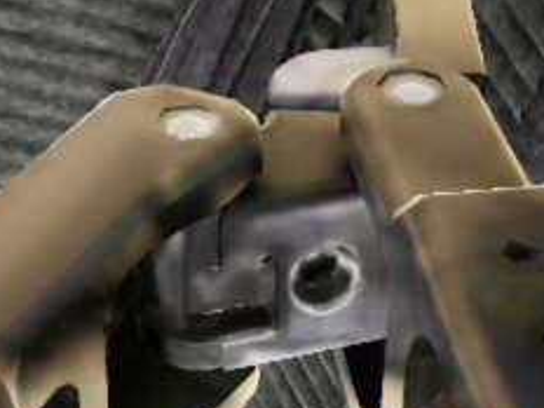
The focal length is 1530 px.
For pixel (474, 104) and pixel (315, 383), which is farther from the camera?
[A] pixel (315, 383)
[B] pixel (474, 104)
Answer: A
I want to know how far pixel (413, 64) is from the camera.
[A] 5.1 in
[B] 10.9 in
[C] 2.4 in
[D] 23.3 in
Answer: A
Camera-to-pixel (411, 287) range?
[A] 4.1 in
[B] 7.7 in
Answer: A
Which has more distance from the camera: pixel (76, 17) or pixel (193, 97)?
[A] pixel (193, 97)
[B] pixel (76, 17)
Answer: B
